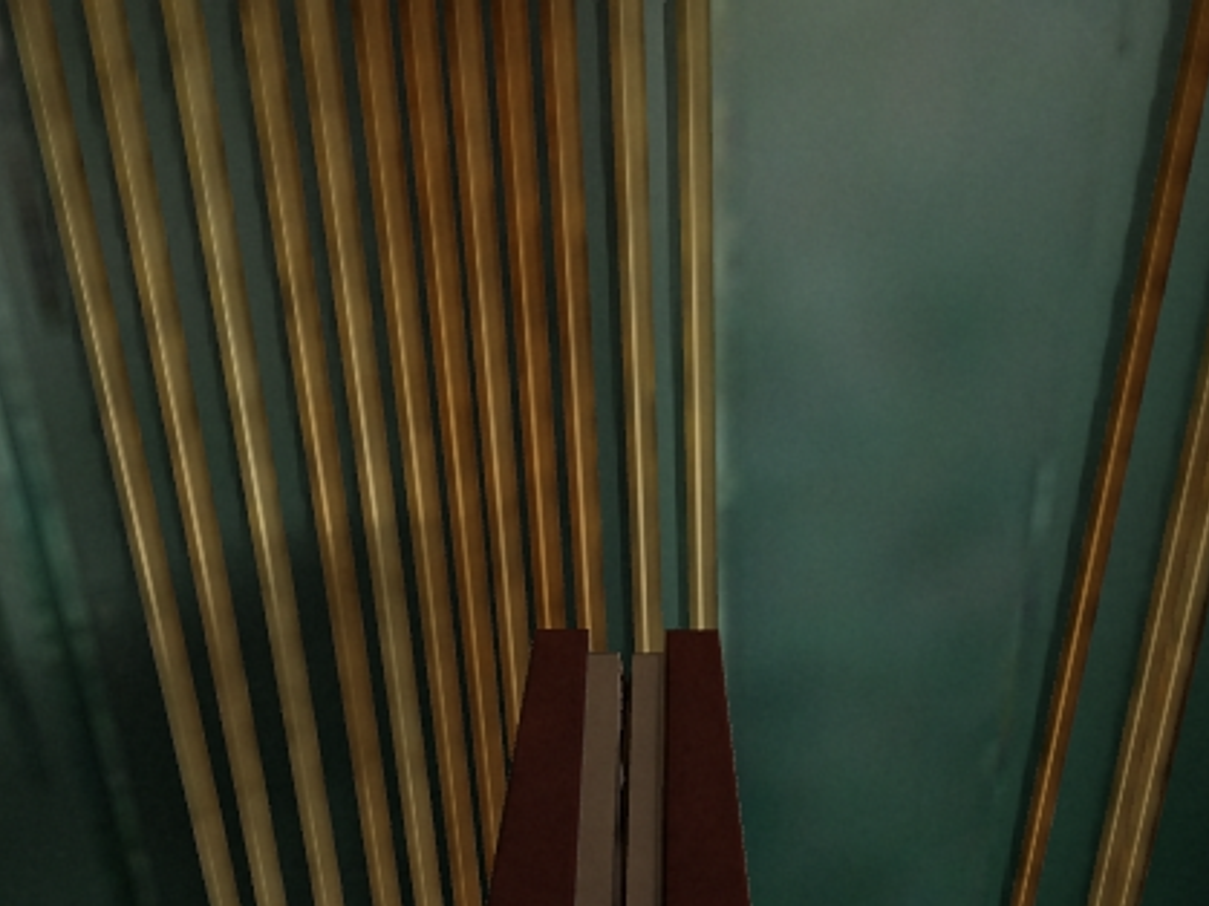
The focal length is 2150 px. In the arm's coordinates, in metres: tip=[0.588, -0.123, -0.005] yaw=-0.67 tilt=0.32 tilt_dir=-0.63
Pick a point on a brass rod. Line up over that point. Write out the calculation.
Brass rod: at (62, 122)
Where the gripper would land: (512, 516)
Offset right in the picture ~ -0.028 m
Offset up in the picture ~ 0.037 m
Picture right, in the arm's axes = (cos(yaw), sin(yaw)) = (cos(-0.67), sin(-0.67)) = (0.784, -0.621)
Picture up, in the arm's axes = (-sin(yaw), cos(yaw)) = (0.621, 0.784)
Move = offset right * picture right + offset up * picture up = -0.028 * (0.784, -0.621) + 0.037 * (0.621, 0.784) = (0.001, 0.046) m
Target = tip + move = (0.588, -0.123) + (0.001, 0.046) = (0.589, -0.077) m
Distance to move = sqrt(0.001**2 + 0.046**2) = 0.046 m
Lined up before the move (within 0.02 m)? 0.046 >= 0.02, so no
